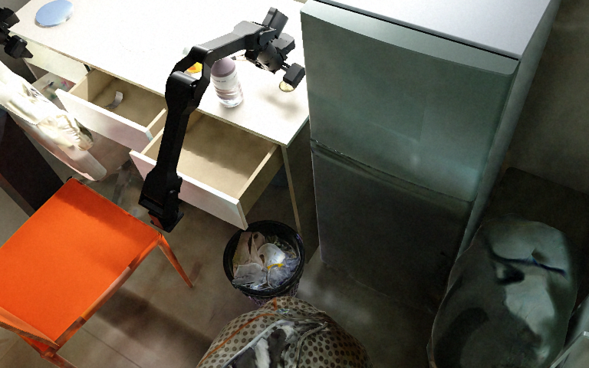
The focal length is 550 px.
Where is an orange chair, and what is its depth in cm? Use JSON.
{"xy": [100, 234], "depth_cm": 178.0}
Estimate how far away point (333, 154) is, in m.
1.51
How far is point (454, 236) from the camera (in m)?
1.51
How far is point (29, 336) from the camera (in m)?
1.48
